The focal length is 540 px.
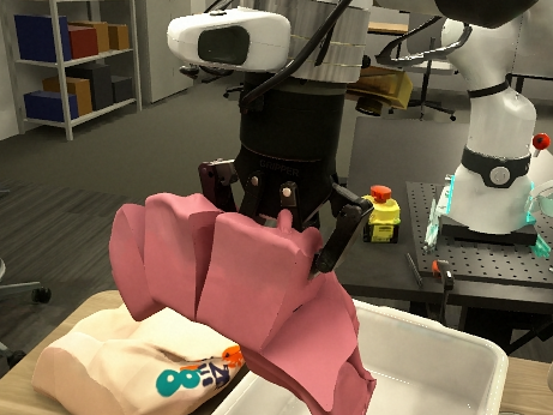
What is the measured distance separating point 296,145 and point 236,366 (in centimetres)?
46.0

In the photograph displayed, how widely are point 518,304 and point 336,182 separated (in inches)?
24.38

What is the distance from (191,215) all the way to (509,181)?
72.5cm

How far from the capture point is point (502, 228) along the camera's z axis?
968 millimetres

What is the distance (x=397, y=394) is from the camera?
2.404ft

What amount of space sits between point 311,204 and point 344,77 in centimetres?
9.2

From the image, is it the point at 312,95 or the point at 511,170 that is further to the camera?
the point at 511,170

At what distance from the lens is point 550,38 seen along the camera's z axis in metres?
0.82

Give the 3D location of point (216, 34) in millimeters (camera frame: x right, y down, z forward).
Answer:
(-35, -102, 324)

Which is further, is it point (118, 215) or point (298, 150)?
point (118, 215)

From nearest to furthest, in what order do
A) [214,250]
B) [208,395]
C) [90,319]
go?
1. [214,250]
2. [208,395]
3. [90,319]

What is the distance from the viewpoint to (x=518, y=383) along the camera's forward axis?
75.9 centimetres

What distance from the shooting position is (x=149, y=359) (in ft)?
2.21

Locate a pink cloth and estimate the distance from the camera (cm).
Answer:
[185, 250], 40.7 cm

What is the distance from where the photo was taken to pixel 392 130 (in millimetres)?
1824

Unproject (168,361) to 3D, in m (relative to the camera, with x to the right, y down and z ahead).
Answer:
(-0.133, 0.191, 0.687)

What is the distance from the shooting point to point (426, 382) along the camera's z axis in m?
0.74

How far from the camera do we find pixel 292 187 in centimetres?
38.4
